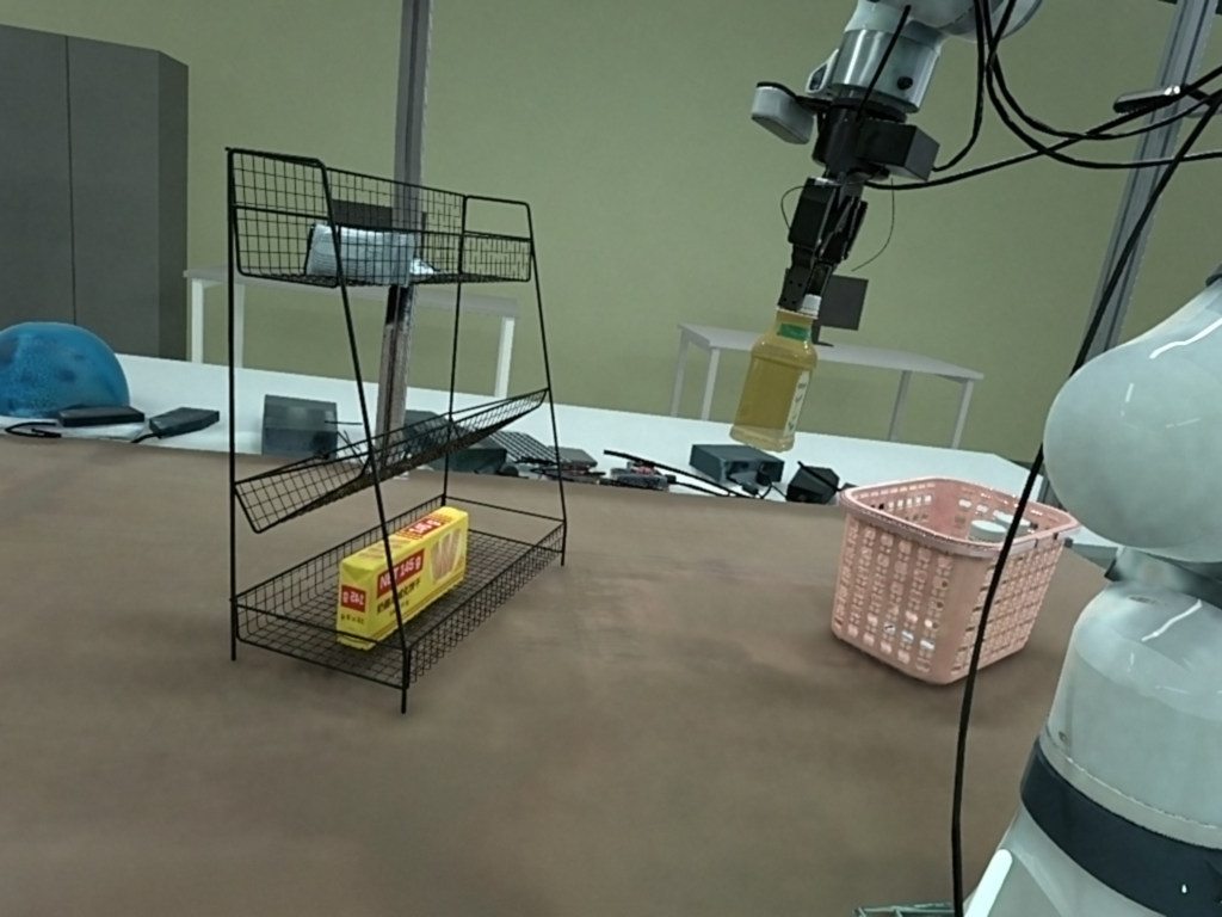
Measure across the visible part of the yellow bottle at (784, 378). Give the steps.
True size ≈ 6.7 cm
Opposite edges: (748, 368), (809, 385)
Size in the image = √((809 − 748)² + (385 − 368)²) = 63 px
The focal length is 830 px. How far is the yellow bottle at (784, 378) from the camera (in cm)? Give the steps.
Distance = focal length × true size / size in the image = 830 × 6.7 / 63 = 88.3 cm
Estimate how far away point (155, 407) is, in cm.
157.8
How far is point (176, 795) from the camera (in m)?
0.583
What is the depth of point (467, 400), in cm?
205.3
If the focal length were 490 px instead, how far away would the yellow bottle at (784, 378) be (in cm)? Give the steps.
Distance = focal length × true size / size in the image = 490 × 6.7 / 63 = 52.1 cm
